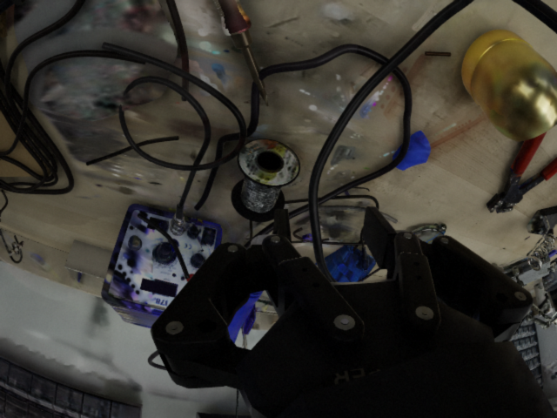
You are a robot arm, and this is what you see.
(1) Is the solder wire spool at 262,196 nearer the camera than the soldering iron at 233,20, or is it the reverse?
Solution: the soldering iron
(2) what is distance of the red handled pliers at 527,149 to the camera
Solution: 7.8 inches
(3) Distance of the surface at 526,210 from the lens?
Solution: 11.9 inches
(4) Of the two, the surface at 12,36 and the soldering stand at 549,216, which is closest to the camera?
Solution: the surface at 12,36
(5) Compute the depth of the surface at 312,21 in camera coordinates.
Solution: 5.9 inches
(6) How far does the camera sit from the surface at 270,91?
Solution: 7.9 inches
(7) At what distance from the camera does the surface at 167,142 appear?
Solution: 9.7 inches
